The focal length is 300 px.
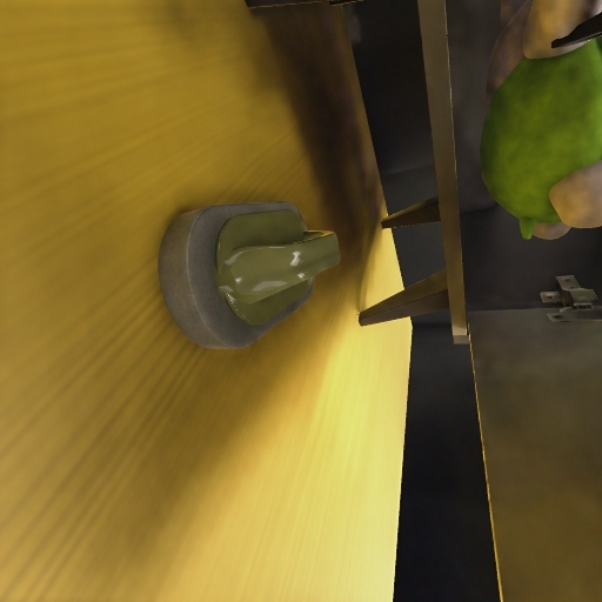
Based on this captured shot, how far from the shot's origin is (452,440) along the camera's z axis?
96.9cm

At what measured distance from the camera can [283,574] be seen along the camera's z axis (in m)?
0.222

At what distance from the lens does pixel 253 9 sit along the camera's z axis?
0.786 ft

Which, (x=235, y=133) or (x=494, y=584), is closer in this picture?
(x=235, y=133)

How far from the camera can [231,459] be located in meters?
0.182

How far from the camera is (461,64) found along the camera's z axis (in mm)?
423

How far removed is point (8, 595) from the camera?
0.303 ft

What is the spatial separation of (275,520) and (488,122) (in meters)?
0.363

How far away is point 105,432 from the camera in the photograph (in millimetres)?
120

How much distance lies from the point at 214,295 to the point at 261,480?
0.139 metres

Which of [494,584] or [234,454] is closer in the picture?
[234,454]

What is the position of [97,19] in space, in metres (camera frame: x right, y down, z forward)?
(-0.087, -0.120, 0.129)

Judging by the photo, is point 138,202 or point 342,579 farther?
point 342,579

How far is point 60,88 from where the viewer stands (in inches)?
4.52

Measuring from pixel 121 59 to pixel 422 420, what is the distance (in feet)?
3.816

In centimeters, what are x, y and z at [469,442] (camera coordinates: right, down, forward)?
(52.6, 44.2, 94.4)

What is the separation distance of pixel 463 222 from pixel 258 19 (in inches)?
17.34
